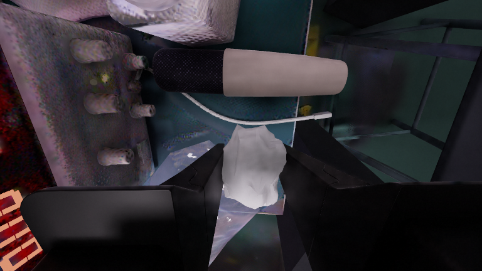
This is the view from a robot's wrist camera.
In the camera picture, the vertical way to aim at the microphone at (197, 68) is up.
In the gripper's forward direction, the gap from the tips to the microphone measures 1.6 inches.
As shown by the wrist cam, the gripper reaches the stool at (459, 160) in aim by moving down.
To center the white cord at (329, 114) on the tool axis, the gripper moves 3.1 inches to the right and 0.2 inches up.
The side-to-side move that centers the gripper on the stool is 14.7 inches to the right.
